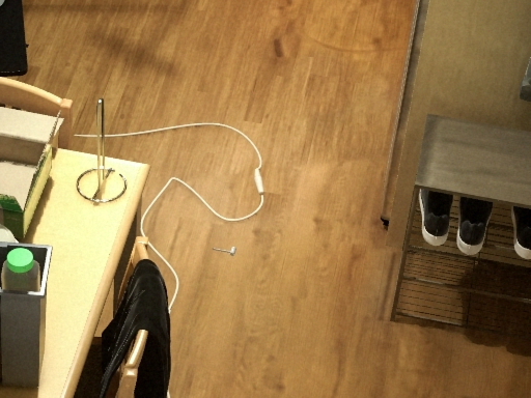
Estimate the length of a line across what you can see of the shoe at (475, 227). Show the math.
Physical size ≈ 8.9 cm
Opposite edges: (458, 224), (486, 229)
Apparent size = √((486 − 458)² + (229 − 224)²) = 28 px
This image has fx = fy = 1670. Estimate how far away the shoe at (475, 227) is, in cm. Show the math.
Depth = focal length × physical size ÷ apparent size = 1670 × 8.9 ÷ 28 = 530.8 cm
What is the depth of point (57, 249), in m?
4.31
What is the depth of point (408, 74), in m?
5.08
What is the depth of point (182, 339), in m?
5.14
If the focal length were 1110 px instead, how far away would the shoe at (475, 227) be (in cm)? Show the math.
Depth = focal length × physical size ÷ apparent size = 1110 × 8.9 ÷ 28 = 352.8 cm
